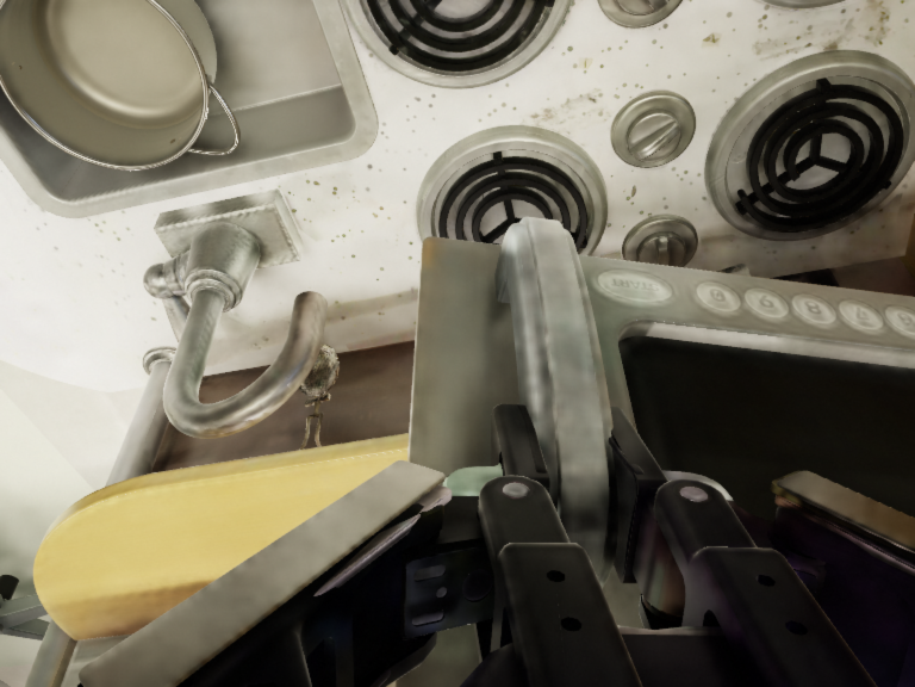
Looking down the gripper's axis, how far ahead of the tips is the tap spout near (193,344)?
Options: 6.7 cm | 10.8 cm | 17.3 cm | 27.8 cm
27.8 cm
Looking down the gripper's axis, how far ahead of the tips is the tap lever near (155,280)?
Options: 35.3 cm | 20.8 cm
35.3 cm
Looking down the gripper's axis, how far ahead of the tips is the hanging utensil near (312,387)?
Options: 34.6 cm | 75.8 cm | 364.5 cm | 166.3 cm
34.6 cm
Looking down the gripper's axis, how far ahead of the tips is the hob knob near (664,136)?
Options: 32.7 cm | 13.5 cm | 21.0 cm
32.7 cm
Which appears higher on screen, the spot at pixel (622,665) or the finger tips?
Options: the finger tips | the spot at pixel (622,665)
the finger tips
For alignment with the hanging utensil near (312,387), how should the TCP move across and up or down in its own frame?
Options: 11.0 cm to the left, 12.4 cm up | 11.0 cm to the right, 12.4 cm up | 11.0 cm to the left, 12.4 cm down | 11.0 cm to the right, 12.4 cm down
11.0 cm to the left, 12.4 cm down
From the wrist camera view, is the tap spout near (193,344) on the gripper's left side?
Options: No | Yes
Yes
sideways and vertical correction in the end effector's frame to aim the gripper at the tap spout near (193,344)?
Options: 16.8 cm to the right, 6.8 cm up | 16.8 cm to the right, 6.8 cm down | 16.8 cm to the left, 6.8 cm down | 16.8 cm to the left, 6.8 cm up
16.8 cm to the left, 6.8 cm down
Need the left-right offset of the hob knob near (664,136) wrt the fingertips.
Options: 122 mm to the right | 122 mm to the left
122 mm to the right
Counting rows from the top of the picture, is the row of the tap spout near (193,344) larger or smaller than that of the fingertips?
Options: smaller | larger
smaller
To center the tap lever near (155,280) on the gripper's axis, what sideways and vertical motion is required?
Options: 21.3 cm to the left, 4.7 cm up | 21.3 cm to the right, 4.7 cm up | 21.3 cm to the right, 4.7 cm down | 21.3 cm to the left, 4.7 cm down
21.3 cm to the left, 4.7 cm down
